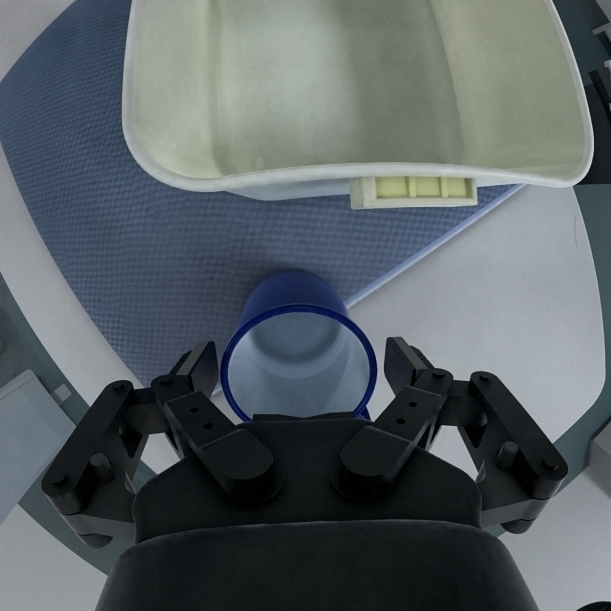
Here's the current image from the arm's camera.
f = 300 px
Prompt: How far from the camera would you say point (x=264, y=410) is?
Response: approximately 0.155 m

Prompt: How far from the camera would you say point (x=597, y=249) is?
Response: approximately 1.009 m

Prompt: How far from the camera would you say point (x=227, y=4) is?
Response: approximately 0.146 m

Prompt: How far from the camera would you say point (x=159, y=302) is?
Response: approximately 0.211 m

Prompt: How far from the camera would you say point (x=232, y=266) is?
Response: approximately 0.207 m

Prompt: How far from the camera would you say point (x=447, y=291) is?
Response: approximately 0.240 m

